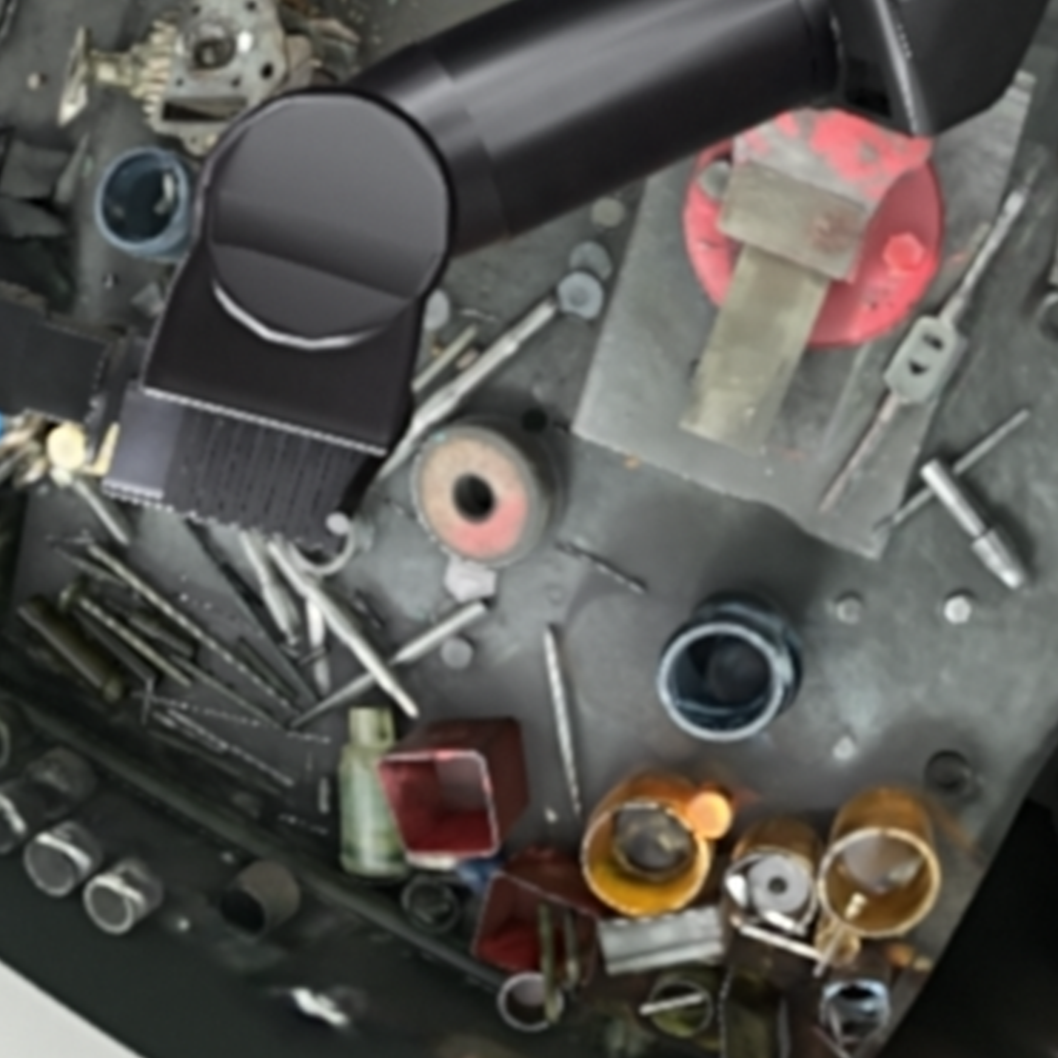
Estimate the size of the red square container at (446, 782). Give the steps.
True span ≈ 10.1 cm
Edge pixels: (385, 790), (526, 783)
Span in pixels = √((526 − 385)² + (790 − 783)²) = 141 px
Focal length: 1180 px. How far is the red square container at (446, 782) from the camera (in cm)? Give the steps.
Depth = focal length × true span ÷ span in pixels = 1180 × 10.1 ÷ 141 = 84.5 cm
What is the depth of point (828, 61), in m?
0.357
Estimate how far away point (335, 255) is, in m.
0.318
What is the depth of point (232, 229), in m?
0.311
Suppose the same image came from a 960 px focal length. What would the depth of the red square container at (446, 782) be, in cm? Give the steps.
Depth = focal length × true span ÷ span in pixels = 960 × 10.1 ÷ 141 = 68.8 cm
